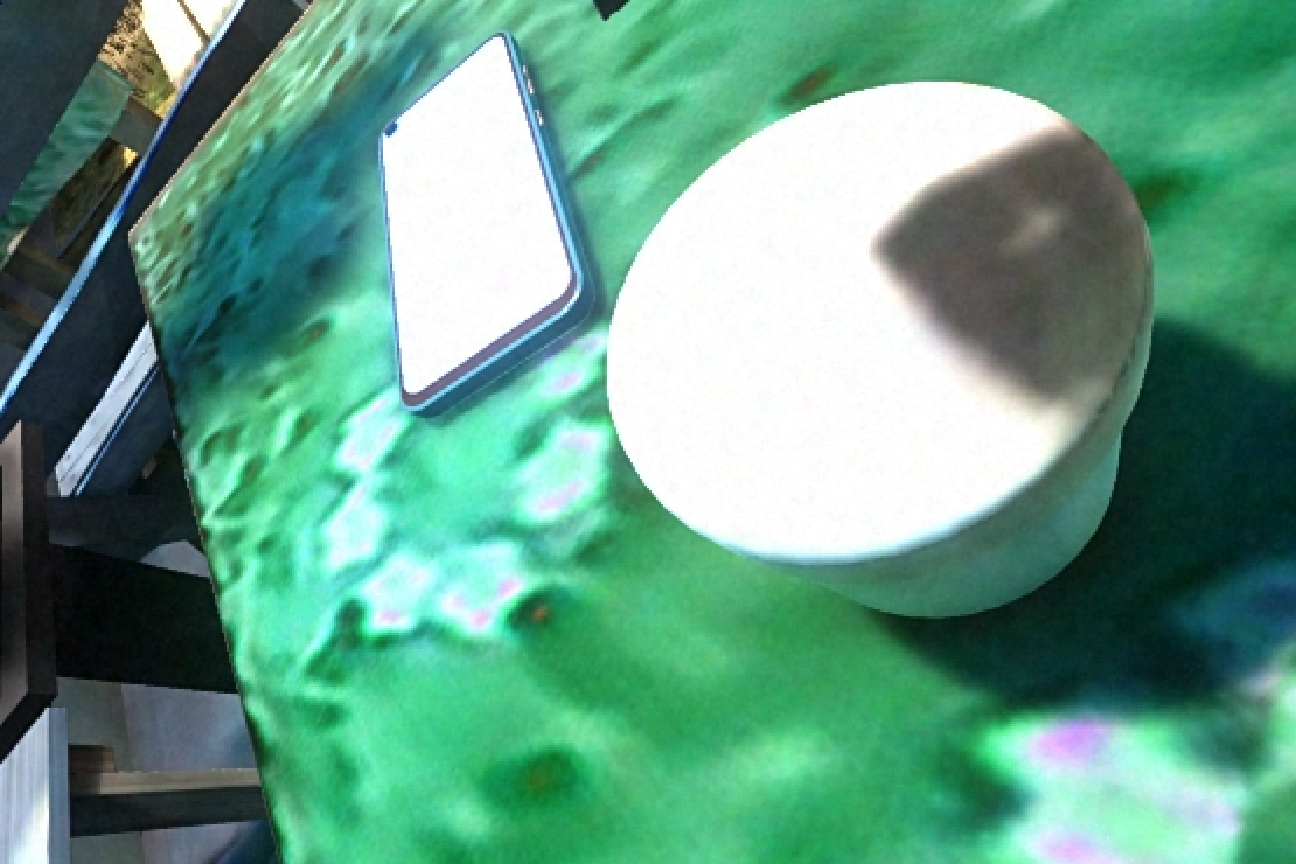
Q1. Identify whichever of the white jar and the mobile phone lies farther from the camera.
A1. The mobile phone

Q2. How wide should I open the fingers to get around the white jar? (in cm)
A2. 7.3 cm

